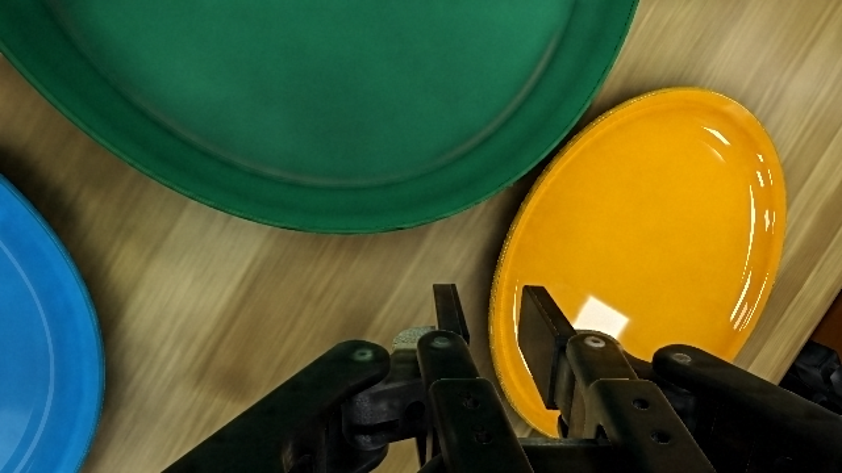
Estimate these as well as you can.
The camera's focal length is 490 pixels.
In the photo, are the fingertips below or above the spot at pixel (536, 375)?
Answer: above
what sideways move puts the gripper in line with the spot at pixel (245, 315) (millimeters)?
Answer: left: 84 mm
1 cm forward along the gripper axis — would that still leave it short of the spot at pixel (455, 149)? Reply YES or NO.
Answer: YES
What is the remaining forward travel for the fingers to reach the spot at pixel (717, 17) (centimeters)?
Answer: roughly 8.4 cm
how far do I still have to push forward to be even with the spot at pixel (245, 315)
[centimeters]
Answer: roughly 1.1 cm
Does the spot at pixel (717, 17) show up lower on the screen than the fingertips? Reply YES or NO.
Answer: NO
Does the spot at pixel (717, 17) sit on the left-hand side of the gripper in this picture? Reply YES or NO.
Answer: NO
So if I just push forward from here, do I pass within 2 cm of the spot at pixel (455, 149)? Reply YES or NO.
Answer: NO
